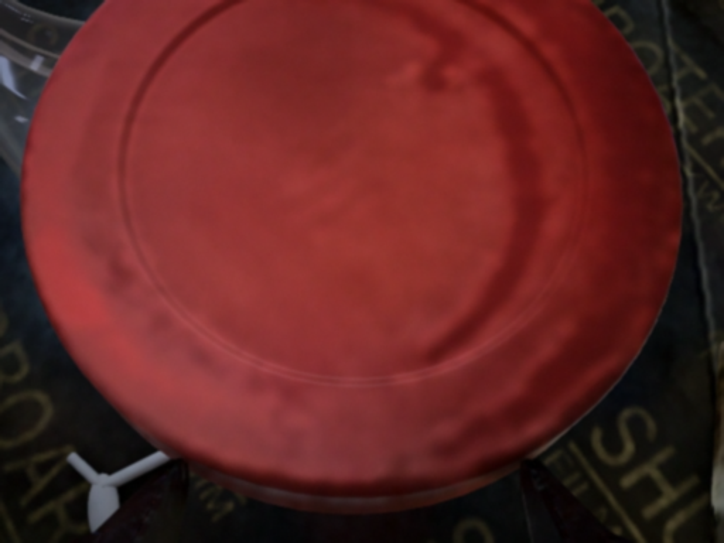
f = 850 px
Is the point at (324, 330) less than 0.07 m away from where the picture was taken? Yes or no?
Answer:
no
Which would the camera see as farther away: the red jar lid seen at (228, 245) or the white stick seen at (105, 502)?
Answer:
the white stick
What distance separates the point at (275, 331) from the camera?
Answer:
about 0.150 m
Tell me how far into the scene the point at (399, 147) sits, measured from the camera.
Answer:
about 0.165 m
Does the camera see the point at (357, 341) at a greater distance than the point at (156, 13)? Yes or no?
Answer:
no
